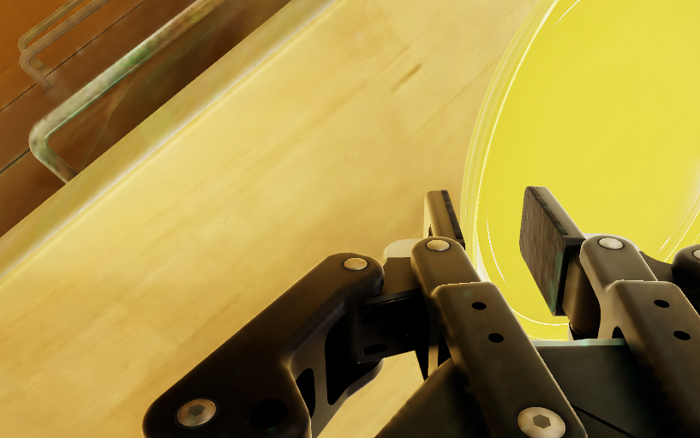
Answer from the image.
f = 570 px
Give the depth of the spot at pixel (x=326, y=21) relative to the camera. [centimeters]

14.5

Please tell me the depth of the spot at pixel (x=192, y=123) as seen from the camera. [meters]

0.140

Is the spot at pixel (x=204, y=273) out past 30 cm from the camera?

No.

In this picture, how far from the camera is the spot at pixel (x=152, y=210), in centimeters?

14.2

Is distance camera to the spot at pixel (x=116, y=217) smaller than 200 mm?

Yes.

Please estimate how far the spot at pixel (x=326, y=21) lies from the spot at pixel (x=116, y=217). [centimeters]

7.1

